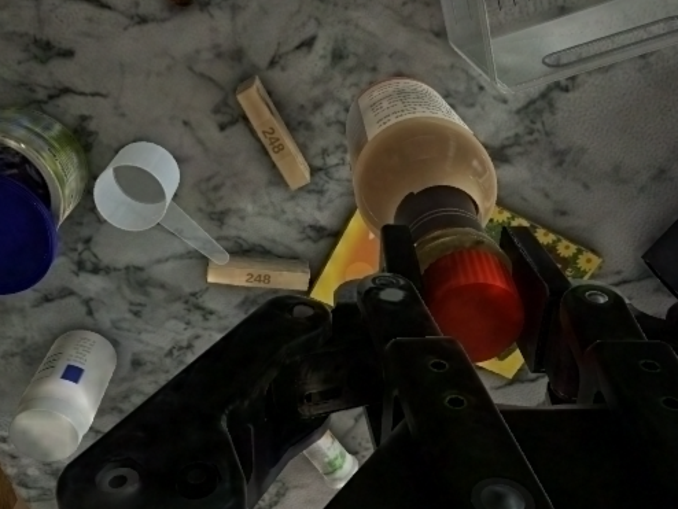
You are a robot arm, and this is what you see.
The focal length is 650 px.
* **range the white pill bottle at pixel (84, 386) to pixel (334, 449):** 213 mm
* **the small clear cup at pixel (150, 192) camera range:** 467 mm
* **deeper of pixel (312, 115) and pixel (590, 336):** pixel (312, 115)
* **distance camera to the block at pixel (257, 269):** 474 mm
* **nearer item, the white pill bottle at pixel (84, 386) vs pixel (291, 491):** the white pill bottle at pixel (84, 386)
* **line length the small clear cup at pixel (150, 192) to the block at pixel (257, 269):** 95 mm
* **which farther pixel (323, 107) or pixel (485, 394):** pixel (323, 107)
